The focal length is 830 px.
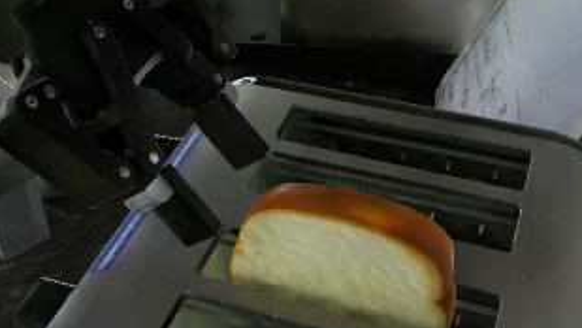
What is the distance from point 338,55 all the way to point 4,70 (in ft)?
1.131

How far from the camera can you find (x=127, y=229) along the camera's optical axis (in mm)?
427

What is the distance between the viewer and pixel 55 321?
1.252 ft

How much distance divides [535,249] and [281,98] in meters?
0.175

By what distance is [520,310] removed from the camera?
385 millimetres

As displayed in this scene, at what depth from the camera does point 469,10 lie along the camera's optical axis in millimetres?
806

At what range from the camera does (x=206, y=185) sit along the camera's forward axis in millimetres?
447

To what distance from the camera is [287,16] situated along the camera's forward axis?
2.840 ft

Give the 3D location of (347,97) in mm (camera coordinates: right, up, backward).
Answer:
(34, 41, -518)

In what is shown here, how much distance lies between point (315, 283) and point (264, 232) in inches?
1.39

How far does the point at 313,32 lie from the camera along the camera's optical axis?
844 millimetres

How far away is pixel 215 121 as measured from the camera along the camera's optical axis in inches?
15.63

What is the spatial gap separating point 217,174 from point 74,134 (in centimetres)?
14.7

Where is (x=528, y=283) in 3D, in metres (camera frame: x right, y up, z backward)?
(0.107, -0.055, -0.398)

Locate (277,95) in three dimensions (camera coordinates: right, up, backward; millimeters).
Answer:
(-9, 42, -515)

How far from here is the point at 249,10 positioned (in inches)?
37.79
